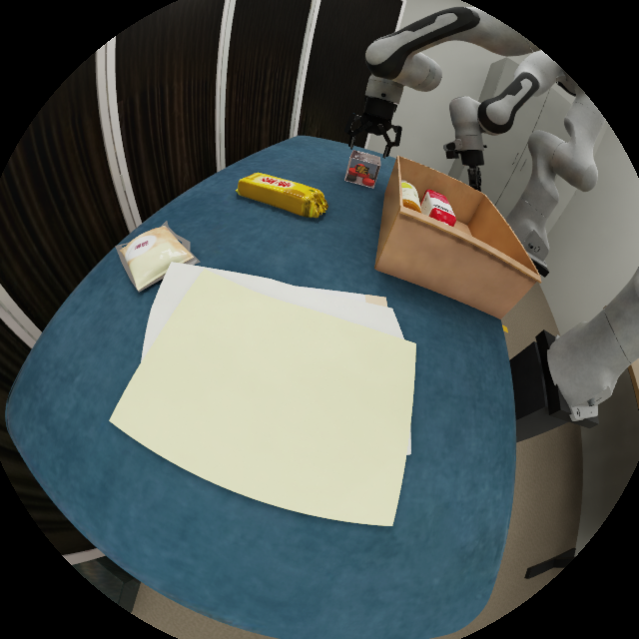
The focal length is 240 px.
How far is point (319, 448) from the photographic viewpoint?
0.645ft

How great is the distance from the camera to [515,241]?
0.334 metres

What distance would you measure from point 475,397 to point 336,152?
2.994ft

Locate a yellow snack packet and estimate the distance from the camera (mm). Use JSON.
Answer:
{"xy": [276, 190], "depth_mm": 399}

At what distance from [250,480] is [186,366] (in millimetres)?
129

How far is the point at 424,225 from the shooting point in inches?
10.95

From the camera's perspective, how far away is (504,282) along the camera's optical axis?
11.60 inches

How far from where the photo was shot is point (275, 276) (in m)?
0.319

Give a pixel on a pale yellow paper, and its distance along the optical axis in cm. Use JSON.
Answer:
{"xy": [207, 379], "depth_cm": 21.7}

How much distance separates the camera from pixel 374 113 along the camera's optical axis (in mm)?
419

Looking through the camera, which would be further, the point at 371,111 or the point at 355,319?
the point at 371,111

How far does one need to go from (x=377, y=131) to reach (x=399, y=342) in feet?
1.800

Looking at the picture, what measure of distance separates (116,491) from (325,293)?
0.340 metres

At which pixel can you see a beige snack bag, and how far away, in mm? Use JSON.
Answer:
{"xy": [158, 255], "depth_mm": 276}

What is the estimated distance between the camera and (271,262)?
33.4cm

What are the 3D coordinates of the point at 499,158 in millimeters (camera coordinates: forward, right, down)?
(1340, 1570, -1405)

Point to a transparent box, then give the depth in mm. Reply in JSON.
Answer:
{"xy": [355, 174], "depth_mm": 548}

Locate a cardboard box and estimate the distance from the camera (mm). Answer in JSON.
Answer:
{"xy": [488, 270], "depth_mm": 292}

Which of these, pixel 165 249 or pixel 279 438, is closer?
pixel 279 438

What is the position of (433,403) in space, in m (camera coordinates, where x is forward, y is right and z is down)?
(0.242, 0.131, 0.096)

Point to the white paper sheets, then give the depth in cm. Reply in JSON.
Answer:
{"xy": [375, 319], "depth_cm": 29.8}

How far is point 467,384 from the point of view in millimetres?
263

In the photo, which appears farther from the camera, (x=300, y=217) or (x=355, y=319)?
(x=300, y=217)
